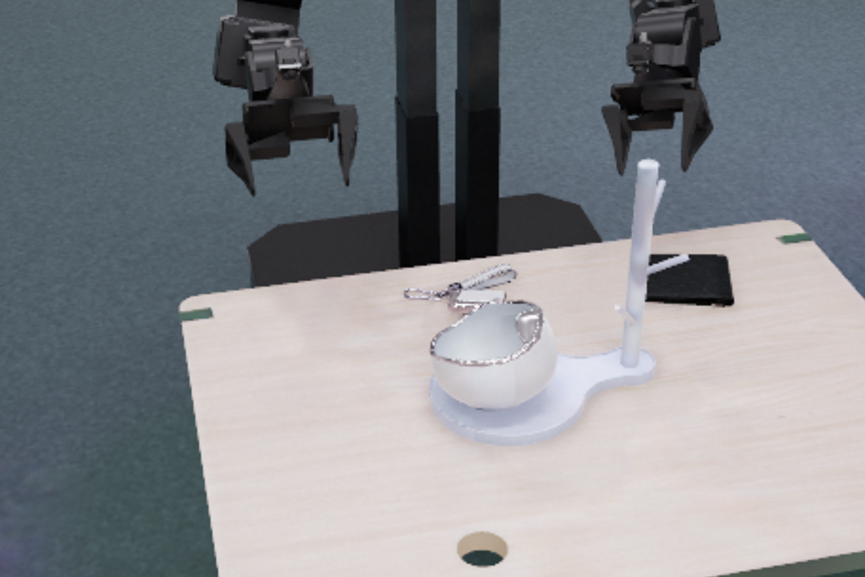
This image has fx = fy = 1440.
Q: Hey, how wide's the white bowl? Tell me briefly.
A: My estimate is 0.13 m.
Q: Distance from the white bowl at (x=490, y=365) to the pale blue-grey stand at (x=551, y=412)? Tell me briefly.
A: The distance is about 0.11 m.
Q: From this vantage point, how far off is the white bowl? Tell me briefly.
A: The white bowl sits about 1.45 m away.
